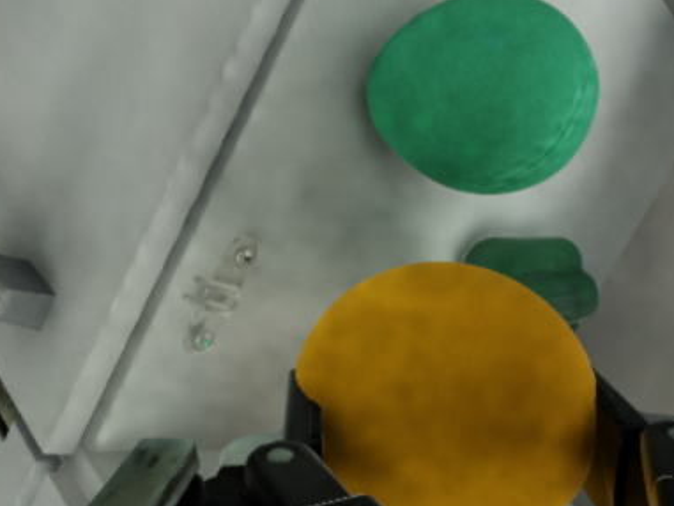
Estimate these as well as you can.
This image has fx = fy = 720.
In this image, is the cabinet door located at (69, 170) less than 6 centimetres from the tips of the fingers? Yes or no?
no

